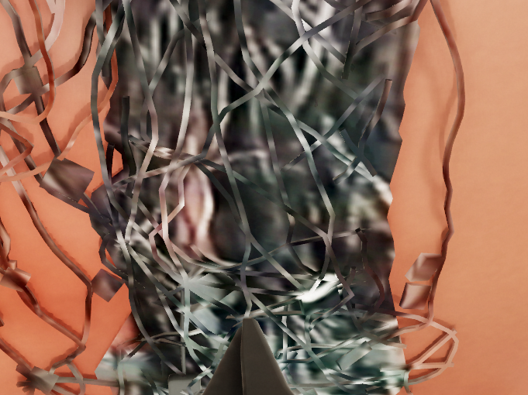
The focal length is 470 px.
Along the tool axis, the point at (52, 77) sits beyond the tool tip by 1.0 inches.
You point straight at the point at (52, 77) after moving 1.7 inches left and 2.3 inches up.
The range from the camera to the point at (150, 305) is 5.7 inches.
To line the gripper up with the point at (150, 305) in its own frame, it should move 1.2 inches left and 0.5 inches down.
